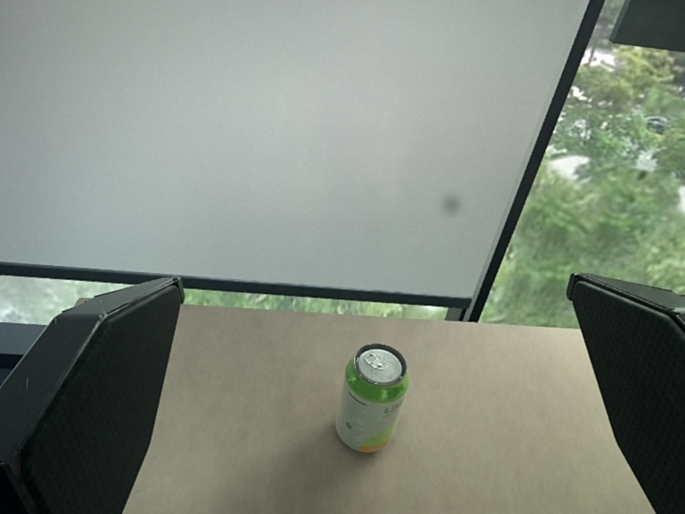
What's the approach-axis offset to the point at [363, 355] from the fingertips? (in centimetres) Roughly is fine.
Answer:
31 centimetres.
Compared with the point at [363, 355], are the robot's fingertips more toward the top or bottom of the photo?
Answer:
Top.
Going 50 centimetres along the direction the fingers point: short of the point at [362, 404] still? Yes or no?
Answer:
No.
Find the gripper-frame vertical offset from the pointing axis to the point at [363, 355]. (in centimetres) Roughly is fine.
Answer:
30 centimetres down.
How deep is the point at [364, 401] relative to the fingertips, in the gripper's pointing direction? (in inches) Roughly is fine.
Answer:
11 inches.
